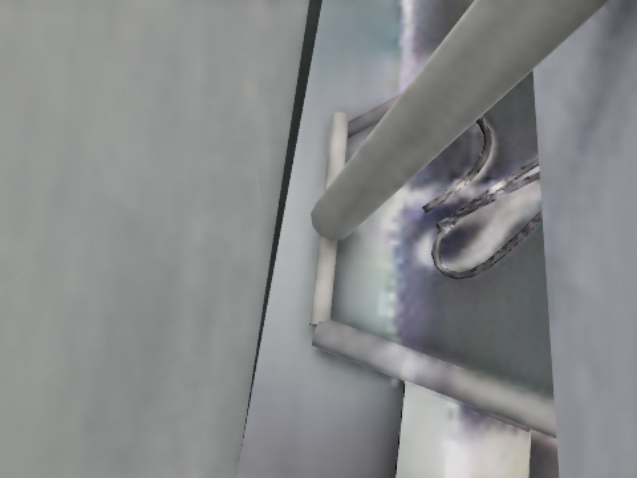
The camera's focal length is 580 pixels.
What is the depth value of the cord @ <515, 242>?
28.7 centimetres.
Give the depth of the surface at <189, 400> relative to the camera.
23.0 centimetres.
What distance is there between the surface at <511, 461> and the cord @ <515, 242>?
10.4 centimetres.
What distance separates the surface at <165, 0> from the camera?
19.5 centimetres.
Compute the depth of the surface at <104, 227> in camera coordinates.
17.0 centimetres.
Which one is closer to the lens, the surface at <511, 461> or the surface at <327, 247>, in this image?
The surface at <511, 461>.
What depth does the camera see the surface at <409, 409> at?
25.8 centimetres.
